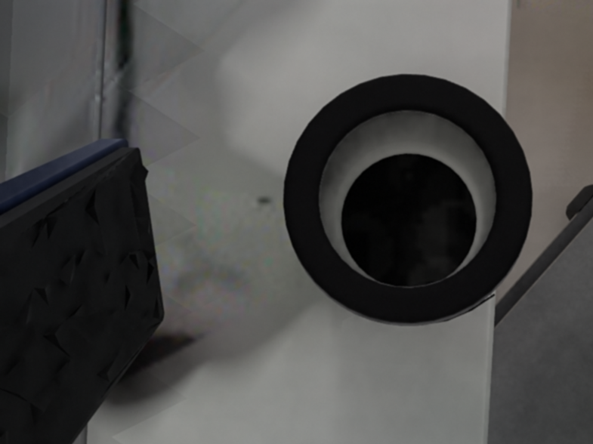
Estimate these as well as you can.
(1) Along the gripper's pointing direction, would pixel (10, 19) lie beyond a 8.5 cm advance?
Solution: yes
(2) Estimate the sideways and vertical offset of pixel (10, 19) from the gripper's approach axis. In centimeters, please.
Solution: left by 11.4 cm / up by 2.3 cm
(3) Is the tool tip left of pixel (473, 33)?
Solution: yes
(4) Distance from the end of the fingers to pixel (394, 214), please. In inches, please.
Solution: 3.8 in
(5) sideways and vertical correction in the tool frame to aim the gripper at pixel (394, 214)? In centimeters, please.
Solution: left by 0.4 cm / down by 2.9 cm
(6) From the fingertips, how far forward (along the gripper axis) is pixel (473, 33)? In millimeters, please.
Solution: 111 mm
